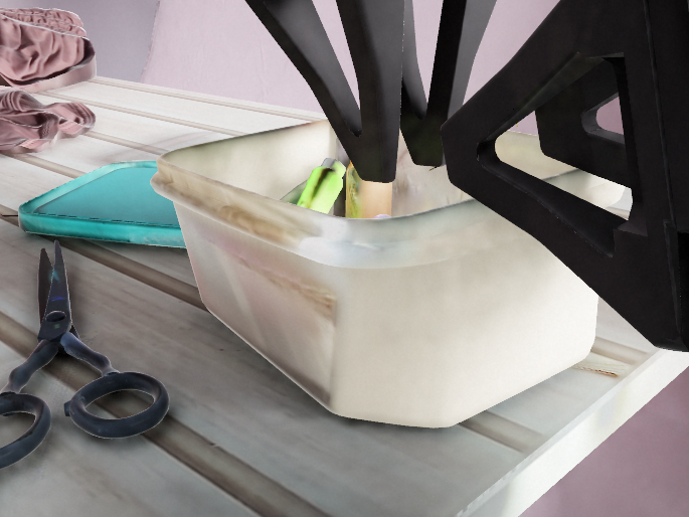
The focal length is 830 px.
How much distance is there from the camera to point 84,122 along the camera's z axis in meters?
0.58

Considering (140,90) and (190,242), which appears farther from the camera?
(140,90)

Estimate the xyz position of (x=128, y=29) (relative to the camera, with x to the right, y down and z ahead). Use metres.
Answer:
(-0.279, -0.295, 1.076)

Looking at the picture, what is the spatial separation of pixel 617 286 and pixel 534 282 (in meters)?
0.07

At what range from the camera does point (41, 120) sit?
0.55 meters

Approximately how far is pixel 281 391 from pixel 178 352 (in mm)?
43

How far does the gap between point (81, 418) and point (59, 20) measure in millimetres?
657

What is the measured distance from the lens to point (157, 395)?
0.22 metres

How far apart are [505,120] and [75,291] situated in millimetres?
197

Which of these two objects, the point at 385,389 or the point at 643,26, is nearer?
the point at 643,26

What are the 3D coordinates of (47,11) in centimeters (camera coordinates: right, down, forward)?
(-27.8, -23.2, 78.5)

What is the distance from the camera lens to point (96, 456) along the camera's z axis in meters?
0.21

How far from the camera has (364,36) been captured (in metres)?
0.21

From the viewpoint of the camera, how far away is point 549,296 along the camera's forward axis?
21.7cm

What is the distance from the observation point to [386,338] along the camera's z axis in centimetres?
19.9

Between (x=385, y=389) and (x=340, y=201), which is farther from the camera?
(x=340, y=201)

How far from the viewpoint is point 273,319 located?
0.23 metres
